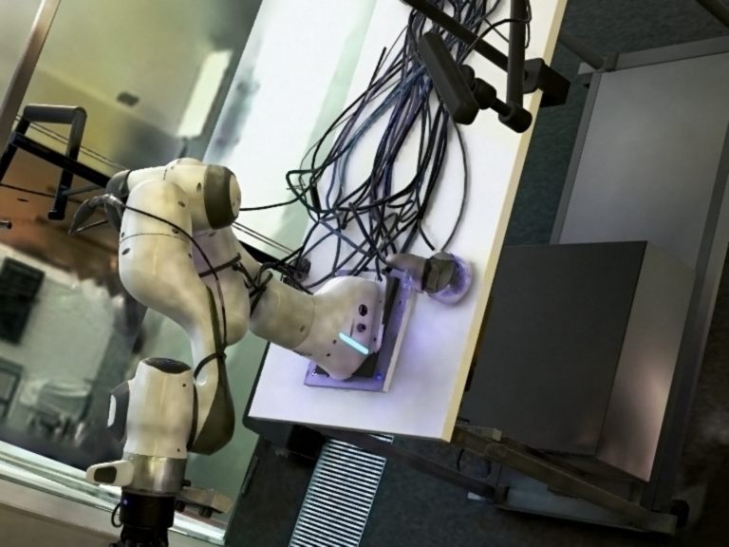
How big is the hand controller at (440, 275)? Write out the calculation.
True span ≈ 15.3 cm
Edge pixels: (393, 253), (468, 288)
Span in pixels = √((468 - 393)² + (288 - 253)²) = 83 px
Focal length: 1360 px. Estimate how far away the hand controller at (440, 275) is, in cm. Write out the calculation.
Depth = focal length · true span / span in pixels = 1360 · 15.3 / 83 = 250.7 cm
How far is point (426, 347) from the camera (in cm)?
253.3
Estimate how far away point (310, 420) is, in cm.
270.6
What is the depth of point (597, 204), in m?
3.327
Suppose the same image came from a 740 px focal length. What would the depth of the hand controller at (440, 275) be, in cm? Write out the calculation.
Depth = focal length · true span / span in pixels = 740 · 15.3 / 83 = 136.4 cm
